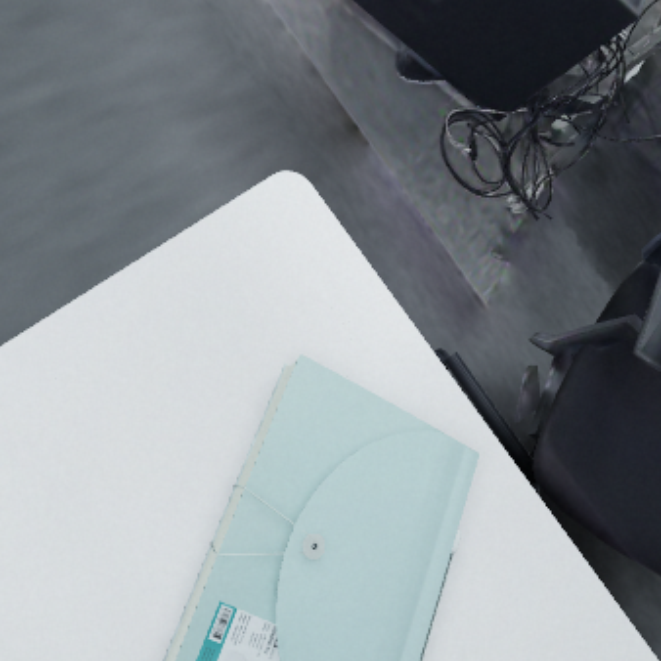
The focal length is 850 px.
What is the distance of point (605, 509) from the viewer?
4.419 ft

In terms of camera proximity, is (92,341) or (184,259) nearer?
(92,341)

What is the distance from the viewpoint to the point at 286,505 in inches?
32.00

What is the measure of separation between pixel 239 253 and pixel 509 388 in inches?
48.75

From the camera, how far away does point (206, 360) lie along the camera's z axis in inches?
33.54

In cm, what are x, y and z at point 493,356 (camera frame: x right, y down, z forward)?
(38.9, 6.3, 200.2)

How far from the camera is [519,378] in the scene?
6.624 feet

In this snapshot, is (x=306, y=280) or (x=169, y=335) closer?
(x=169, y=335)

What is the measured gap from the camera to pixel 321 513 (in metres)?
0.822

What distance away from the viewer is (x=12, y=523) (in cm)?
73.9

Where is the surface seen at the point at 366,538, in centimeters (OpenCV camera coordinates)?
(3.6, 20.7, 84.0)

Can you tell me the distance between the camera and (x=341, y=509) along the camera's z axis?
833 mm

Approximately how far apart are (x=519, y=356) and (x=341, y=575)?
130.8 centimetres

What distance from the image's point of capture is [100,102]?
1.728m

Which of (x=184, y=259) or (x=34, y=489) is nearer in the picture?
(x=34, y=489)

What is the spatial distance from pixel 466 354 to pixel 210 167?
2.360ft

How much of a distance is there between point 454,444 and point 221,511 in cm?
26.2
